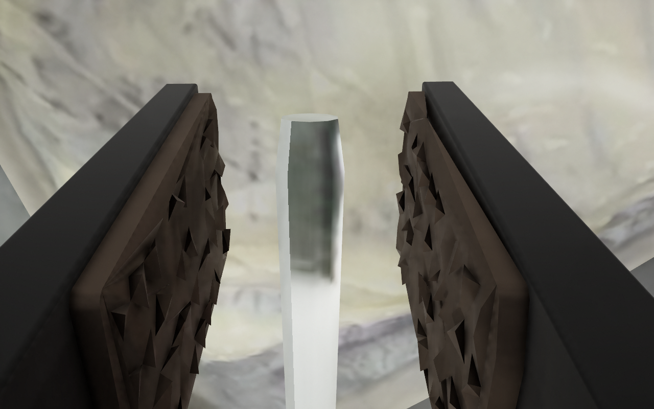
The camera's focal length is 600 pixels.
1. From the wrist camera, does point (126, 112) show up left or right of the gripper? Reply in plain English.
Relative to the gripper, point (126, 112) is on the left.
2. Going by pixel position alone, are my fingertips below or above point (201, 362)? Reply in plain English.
The fingertips appear above point (201, 362) in the photo.
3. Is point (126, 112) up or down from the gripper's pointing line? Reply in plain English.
To aim directly at point (126, 112), the end effector must shift, in its own frame, down.
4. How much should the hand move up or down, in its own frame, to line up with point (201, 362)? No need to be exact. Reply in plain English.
In the tool frame, the up-or-down offset from the tool line to point (201, 362) is 12 centimeters down.
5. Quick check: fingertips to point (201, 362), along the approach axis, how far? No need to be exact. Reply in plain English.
The gripper's remaining advance to be level with point (201, 362) is 10 centimeters.
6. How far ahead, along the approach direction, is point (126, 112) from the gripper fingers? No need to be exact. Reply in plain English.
The forward distance from the fingertips along the tool axis to point (126, 112) is 11 centimeters.
